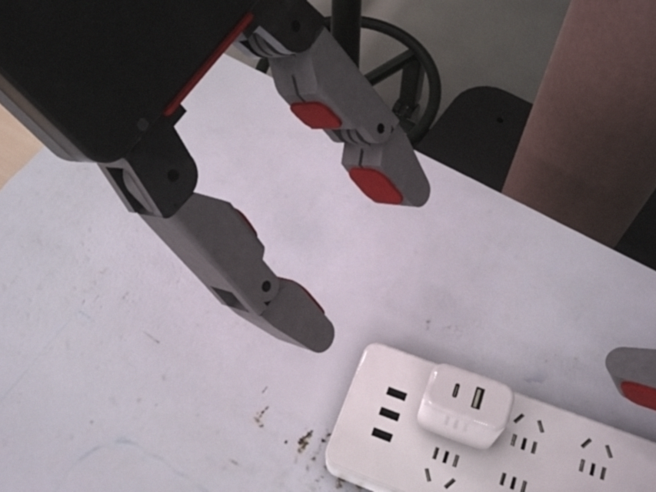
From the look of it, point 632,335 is 53.5 centimetres from the camera.
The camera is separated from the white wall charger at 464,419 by 43.0 centimetres.
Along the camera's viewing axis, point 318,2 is 169.8 centimetres out.
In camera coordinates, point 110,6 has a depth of 31.6 centimetres.
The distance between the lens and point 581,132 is 74.3 centimetres.
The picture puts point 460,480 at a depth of 46.1 centimetres.
